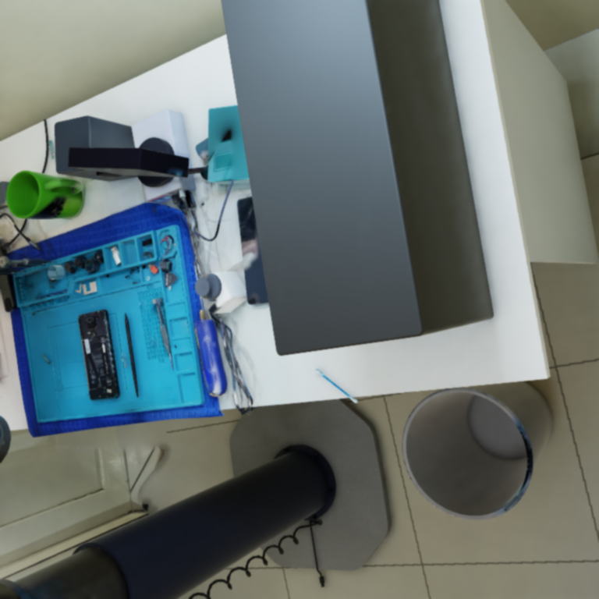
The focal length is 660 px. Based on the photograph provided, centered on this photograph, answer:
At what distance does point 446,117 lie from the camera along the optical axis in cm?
80.3

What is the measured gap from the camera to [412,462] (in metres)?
1.38

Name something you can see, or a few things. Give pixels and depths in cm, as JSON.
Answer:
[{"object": "green container", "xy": [45, 199], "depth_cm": 115.4}, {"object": "grey bucket", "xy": [448, 434], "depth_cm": 154.7}, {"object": "white bottle", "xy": [230, 292], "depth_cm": 100.1}, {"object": "light blue silicone mat", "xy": [60, 334], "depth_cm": 126.8}, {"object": "dark computer case", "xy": [373, 210], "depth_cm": 64.9}]

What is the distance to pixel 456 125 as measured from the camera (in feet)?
2.74

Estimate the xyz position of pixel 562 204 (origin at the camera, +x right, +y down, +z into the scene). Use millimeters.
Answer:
(476, -171, 1200)

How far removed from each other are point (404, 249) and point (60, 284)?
83.7cm

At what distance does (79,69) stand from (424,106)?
0.69 metres

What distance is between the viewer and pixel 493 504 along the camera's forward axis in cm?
133.4

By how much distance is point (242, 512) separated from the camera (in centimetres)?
151.3

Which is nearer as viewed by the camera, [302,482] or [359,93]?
[359,93]

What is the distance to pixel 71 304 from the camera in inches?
49.11

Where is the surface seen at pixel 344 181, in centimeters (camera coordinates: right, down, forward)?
(4.5, -11.8, 66.4)

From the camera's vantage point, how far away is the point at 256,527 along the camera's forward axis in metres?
1.53

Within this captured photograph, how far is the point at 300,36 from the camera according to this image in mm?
684

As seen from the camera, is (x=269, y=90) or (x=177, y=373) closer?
(x=269, y=90)

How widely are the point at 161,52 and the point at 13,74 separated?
0.25 m

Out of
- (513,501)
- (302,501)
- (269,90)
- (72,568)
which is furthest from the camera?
(302,501)

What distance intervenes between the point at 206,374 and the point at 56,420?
16.24 inches
